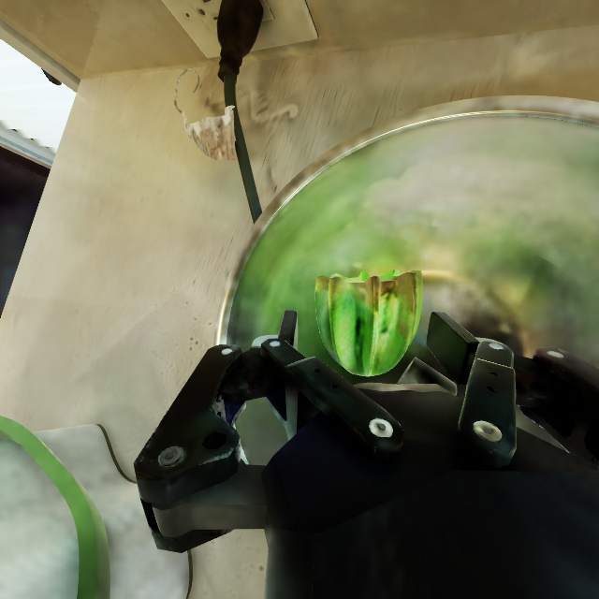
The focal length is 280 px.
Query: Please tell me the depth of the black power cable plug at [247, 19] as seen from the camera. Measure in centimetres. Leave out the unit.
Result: 20.0
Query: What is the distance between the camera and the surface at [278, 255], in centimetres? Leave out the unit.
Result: 15.8
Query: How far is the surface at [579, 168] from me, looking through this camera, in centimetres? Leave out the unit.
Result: 10.7
